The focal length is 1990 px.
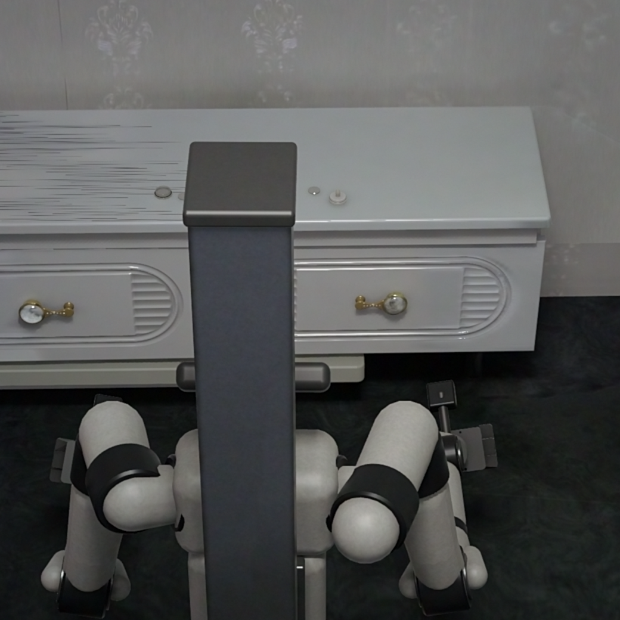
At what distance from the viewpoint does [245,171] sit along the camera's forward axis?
198.3 centimetres

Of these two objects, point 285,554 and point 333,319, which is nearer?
point 285,554

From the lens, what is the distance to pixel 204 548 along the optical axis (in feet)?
7.30

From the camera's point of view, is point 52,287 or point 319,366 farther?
point 52,287

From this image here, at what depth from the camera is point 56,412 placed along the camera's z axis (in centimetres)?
353.1

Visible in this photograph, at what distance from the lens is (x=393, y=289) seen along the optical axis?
10.956 feet

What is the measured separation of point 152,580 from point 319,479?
91.4cm

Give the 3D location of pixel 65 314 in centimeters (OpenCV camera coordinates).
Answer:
(-40.8, 0.7, 332.6)

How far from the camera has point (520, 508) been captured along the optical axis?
3339 millimetres

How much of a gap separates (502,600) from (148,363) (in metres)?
0.73

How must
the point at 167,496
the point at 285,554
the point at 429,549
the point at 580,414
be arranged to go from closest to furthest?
the point at 285,554
the point at 167,496
the point at 429,549
the point at 580,414

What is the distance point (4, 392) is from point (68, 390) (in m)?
0.12

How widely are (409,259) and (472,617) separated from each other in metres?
0.60

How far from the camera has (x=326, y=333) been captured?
11.155 feet

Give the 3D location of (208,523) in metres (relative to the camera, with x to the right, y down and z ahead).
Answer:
(-0.112, 0.235, 2.198)

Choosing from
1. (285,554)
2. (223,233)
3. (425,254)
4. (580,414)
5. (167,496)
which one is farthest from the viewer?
(580,414)

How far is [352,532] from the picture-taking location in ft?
7.66

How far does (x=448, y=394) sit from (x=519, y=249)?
36.1cm

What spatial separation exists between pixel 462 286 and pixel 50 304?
27.23 inches

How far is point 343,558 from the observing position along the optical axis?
10.661ft

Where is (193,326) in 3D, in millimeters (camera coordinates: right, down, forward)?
(-118, 17, 2026)

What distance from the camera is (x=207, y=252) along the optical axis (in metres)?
1.96

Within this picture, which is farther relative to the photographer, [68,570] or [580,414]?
[580,414]
